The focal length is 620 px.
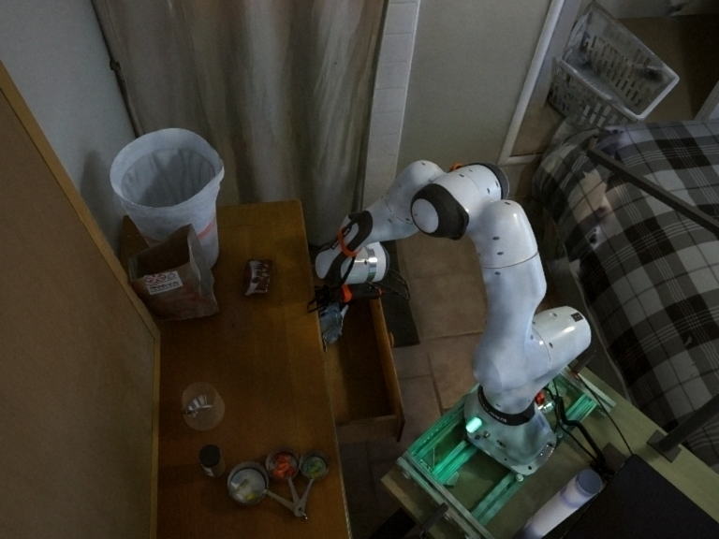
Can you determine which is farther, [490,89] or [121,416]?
[490,89]

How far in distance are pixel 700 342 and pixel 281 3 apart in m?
1.580

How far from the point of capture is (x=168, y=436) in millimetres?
1359

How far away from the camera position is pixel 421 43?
6.957ft

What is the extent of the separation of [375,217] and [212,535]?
0.736m

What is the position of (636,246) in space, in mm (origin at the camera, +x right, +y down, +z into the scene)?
(911, -76, 2027)

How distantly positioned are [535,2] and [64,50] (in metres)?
1.484

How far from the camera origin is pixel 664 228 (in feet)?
6.530

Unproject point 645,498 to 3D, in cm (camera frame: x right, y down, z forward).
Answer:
(58.1, 46.5, 125.1)

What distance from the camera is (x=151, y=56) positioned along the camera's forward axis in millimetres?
1855

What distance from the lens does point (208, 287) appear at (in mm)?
1484

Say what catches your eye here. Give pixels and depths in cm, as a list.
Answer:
- laundry basket (580, 91): 262.5 cm
- paper bag (162, 277): 130.7 cm
- snack wrapper (255, 271): 157.9 cm
- metal measuring cup (253, 468): 132.1 cm

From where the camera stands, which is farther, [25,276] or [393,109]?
[393,109]

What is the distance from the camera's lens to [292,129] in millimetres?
2228

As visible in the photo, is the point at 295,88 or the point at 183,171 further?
the point at 295,88

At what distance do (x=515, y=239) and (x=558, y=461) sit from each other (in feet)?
2.176

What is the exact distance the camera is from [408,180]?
4.039 feet

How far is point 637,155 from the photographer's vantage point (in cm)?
215.4
